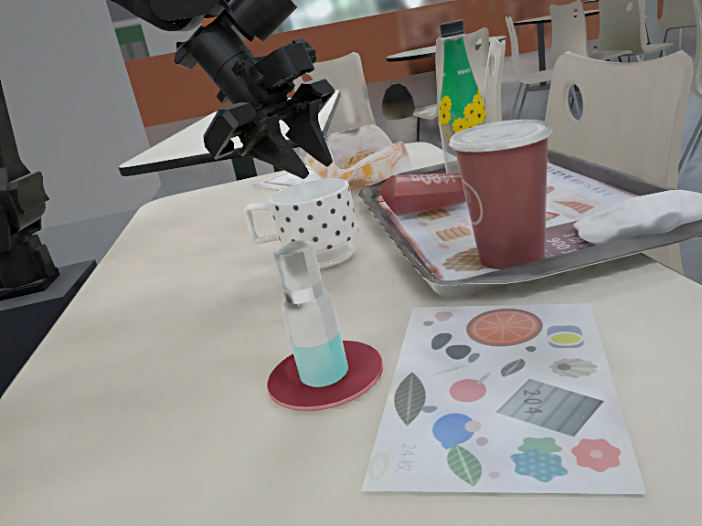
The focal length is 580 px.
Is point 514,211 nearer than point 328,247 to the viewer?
Yes

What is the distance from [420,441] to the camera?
0.348 m

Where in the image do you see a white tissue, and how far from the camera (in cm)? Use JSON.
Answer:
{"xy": [681, 207], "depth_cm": 51.4}

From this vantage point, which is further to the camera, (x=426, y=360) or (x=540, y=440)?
(x=426, y=360)

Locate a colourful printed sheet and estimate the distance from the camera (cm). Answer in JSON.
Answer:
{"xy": [570, 433], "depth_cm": 33.0}

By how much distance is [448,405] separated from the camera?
376mm

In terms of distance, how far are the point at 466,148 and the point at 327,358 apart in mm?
220

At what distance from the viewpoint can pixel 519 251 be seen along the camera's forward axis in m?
0.526

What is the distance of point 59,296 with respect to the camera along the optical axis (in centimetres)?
74.1

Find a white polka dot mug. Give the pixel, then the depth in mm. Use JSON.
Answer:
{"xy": [299, 216], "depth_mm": 606}

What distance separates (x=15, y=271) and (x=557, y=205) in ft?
2.256

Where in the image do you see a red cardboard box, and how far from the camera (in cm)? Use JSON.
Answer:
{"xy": [398, 194], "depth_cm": 69.9}

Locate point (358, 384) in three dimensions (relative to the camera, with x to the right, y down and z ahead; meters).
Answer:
(0.006, 0.087, 0.414)

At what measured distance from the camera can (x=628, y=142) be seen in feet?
3.101

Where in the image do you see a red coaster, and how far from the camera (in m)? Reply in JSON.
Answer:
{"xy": [318, 398], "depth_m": 0.408}

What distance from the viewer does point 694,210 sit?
1.686 feet

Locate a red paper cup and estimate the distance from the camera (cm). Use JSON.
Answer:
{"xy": [494, 205], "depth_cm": 51.0}

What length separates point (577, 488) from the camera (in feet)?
0.963

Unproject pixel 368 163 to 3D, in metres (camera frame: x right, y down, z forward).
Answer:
(0.027, -0.152, 0.881)

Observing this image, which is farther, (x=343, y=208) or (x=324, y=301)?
(x=343, y=208)

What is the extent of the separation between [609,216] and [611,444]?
281 millimetres

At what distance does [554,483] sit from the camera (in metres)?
0.299

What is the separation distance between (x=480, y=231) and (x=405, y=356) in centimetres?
15.9
